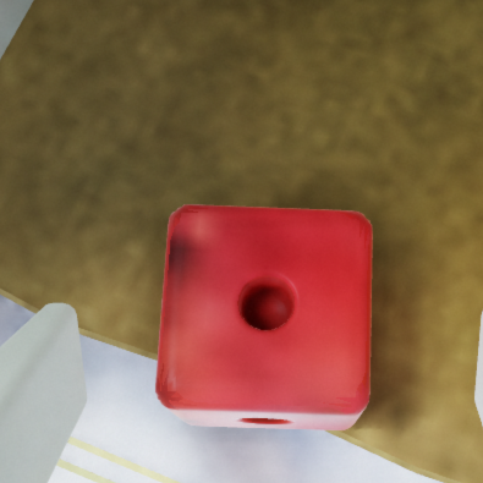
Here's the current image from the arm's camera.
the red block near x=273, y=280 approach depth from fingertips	0.7 cm.
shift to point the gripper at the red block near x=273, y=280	Left 0.1 cm, up 1.0 cm.
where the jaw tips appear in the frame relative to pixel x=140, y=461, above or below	Above.
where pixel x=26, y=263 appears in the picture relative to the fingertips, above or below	Above.
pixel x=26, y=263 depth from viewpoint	17.4 cm.
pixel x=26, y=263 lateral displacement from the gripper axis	Left 5.5 cm.
